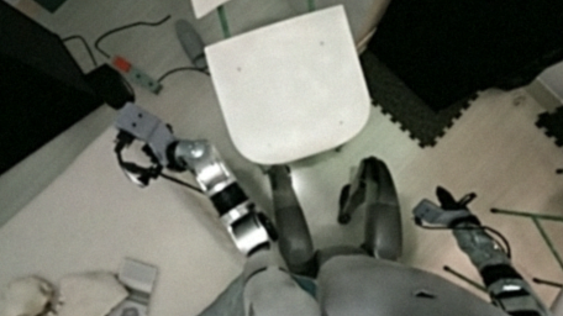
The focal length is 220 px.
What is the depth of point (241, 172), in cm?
109.7
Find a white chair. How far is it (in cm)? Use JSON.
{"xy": [263, 82], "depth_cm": 69.0}
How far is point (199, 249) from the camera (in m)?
0.678
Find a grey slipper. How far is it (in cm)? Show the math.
Position in the image: (195, 53)
Opposite edges: (180, 19), (205, 69)
Size in pixels = √((205 − 180)² + (69 − 19)²) = 56 px
Physical size ≈ 27.8 cm
Depth = focal length × physical size ÷ size in pixels = 220 × 27.8 ÷ 56 = 109.2 cm
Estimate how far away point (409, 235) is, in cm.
108.7
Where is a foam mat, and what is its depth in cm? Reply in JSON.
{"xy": [411, 106], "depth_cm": 108.8}
